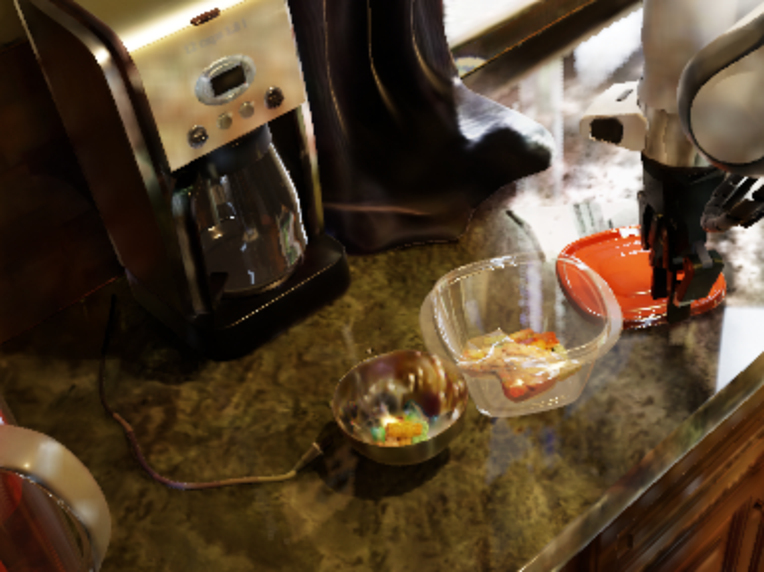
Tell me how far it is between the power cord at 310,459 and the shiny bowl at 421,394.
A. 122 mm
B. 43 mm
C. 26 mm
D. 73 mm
A. 122 mm

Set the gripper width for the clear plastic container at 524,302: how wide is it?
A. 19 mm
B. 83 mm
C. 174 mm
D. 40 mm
C. 174 mm

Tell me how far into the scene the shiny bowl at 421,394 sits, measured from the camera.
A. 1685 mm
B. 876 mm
B. 876 mm

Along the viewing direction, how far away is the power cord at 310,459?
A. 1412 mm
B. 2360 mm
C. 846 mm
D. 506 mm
C. 846 mm

